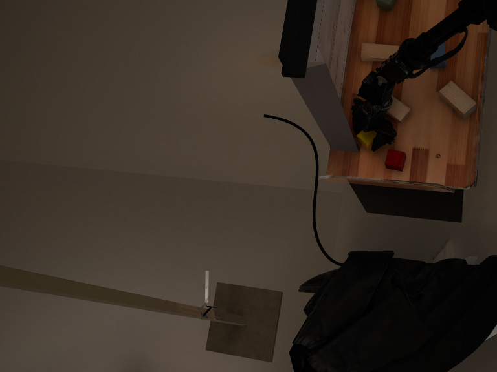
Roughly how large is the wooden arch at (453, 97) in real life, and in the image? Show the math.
Real span ≈ 6.6 cm
Endpoints: (443, 87), (471, 113)
Apparent span = √((471 − 443)² + (113 − 87)²) = 38 px
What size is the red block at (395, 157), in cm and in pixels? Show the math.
Real span ≈ 3.5 cm
Endpoints: (393, 169), (397, 150)
Apparent span = √((397 − 393)² + (169 − 150)²) = 19 px
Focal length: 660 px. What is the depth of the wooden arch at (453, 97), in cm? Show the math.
Distance = focal length × real span ÷ apparent span = 660 × 6.6 ÷ 38 = 114.6 cm
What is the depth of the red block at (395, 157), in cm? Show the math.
Distance = focal length × real span ÷ apparent span = 660 × 3.5 ÷ 19 = 121.6 cm
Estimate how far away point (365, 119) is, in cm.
109.2
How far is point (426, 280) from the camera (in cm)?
111.4
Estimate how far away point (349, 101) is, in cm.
122.8
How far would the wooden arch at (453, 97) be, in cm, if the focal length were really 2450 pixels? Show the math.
Distance = focal length × real span ÷ apparent span = 2450 × 6.6 ÷ 38 = 425.5 cm
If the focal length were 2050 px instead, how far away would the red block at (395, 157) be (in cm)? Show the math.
Distance = focal length × real span ÷ apparent span = 2050 × 3.5 ÷ 19 = 377.6 cm
